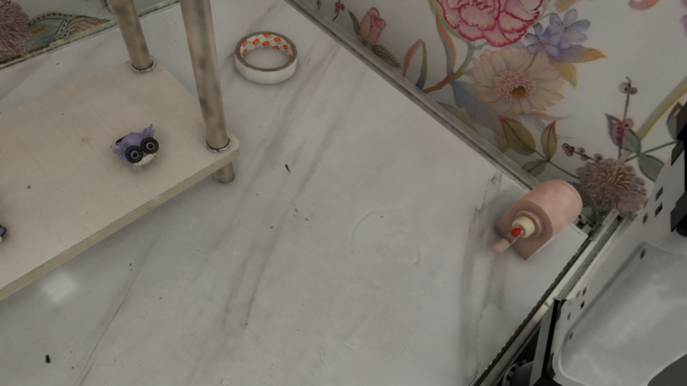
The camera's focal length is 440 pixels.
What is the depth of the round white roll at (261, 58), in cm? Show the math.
Actual size ≈ 8.8 cm
Edge pixels: (235, 58), (296, 58)
Size in pixels = 296 − 235 = 61 px
Depth = focal length × actual size / size in pixels = 440 × 8.8 / 61 = 63.5 cm
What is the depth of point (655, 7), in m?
0.453
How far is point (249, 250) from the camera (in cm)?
50.0
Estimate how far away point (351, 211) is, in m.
0.547
